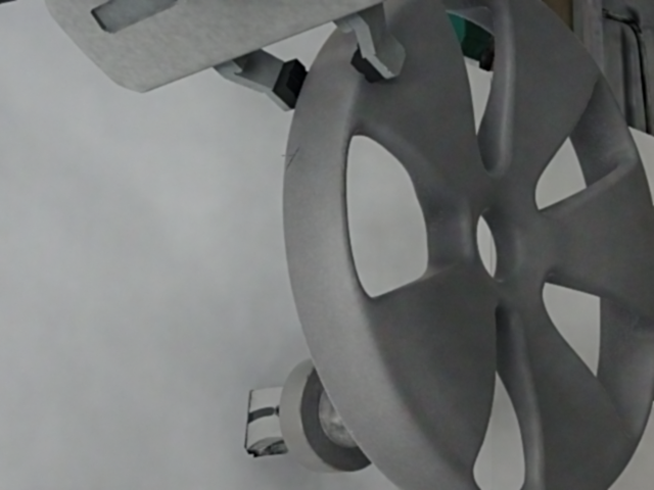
What's the camera's distance to the gray wheel at (419,398)? Roughly is fine. 54 cm.
Of point (568,5) and point (407,466), which is a longer way from the camera? Point (568,5).
Which is farther out, point (623,257) or point (360,59)? Point (623,257).
Distance of point (430,199) from the lens? Roughly is fine. 61 cm.
Find the depth of point (432,264). Roughly is fine. 62 cm.
Using depth, how far is point (432,264) from the gray wheel at (419,398)? Roughly is fine. 10 cm.
What's the depth of point (289,156) in this frame? Roughly is fine. 56 cm.
If you stretched a string from point (360,59) straight to point (568,5), how long would it be? Roughly is fine. 110 cm.
